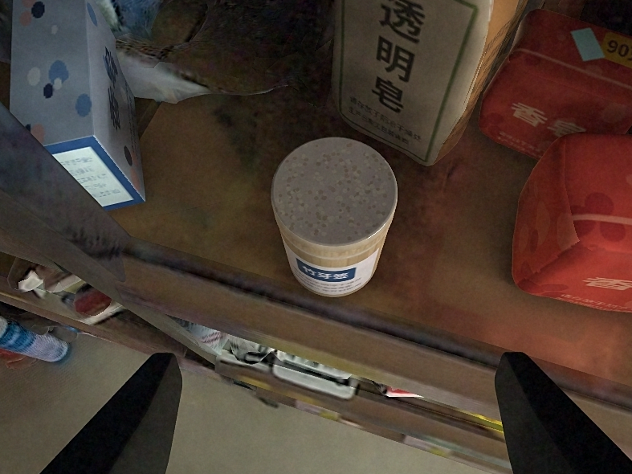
Q: Less than 0.13 metres from the camera: is that where the red packet @ column 547, row 82 is? Return a boolean.
A: false
Q: What's the range from the camera to the point at column 172, row 415?
A: 0.094 metres
Q: Given the beige toothpick tub @ column 328, row 284 and the blue white can @ column 43, row 345, return the one closer to the camera.
A: the beige toothpick tub
Q: What is the depth value of the point at column 51, row 247?
A: 0.228 metres
Q: Tell me the distance from the camera to the point at column 364, row 278.
A: 0.216 metres
Q: The point at column 59, row 90 is how far from the camera?
A: 0.207 metres
